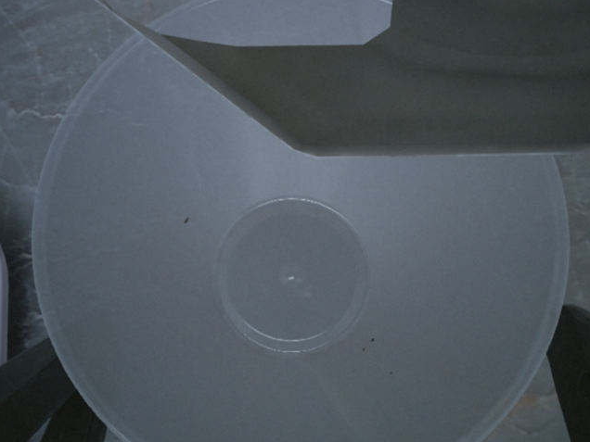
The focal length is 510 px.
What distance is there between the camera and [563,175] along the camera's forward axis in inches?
7.05

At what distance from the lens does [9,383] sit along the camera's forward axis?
0.076m

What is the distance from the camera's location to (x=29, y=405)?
0.076 metres

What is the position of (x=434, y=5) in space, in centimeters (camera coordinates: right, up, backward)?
(0.5, 0.8, -1.9)

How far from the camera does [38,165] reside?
6.90 inches

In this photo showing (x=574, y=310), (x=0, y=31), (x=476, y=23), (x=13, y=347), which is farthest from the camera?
(x=0, y=31)

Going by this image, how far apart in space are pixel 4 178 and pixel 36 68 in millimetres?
41

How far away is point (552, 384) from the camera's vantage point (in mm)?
165

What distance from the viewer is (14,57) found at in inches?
7.19

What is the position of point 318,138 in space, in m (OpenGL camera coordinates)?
(0.001, 0.003, -0.021)

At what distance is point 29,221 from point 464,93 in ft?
0.585

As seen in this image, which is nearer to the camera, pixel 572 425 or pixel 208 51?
pixel 208 51

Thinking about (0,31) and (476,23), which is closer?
(476,23)

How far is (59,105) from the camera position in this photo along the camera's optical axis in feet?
0.589

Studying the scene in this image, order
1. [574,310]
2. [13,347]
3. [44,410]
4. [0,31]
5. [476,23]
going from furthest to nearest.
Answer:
[0,31]
[13,347]
[574,310]
[44,410]
[476,23]

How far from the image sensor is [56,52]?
0.183 meters

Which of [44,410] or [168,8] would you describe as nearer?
[44,410]

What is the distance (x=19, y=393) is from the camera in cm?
7.4

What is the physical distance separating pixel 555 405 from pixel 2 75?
8.56 inches

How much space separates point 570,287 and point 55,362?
0.158 metres

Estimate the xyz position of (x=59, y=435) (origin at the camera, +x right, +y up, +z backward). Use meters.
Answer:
(-0.044, -0.040, -0.096)

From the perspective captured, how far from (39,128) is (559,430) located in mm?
199
